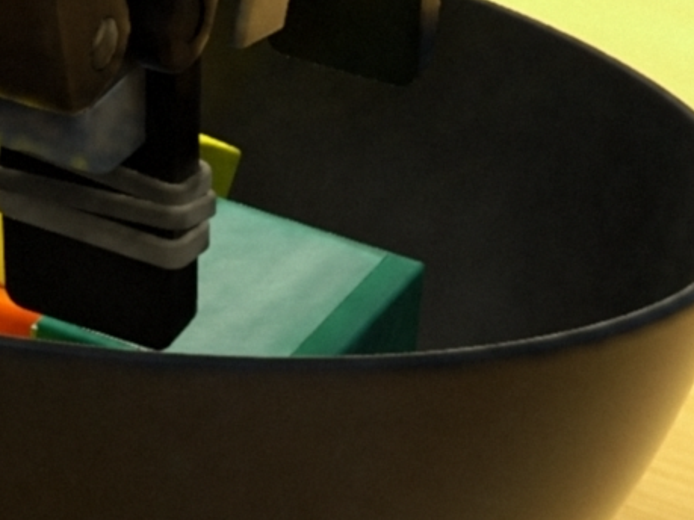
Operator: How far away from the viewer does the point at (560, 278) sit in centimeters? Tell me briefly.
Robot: About 37.4 centimeters.
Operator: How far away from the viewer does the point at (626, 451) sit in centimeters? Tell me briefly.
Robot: About 29.5 centimeters.
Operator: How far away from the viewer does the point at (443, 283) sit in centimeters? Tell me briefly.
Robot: About 39.0 centimeters.
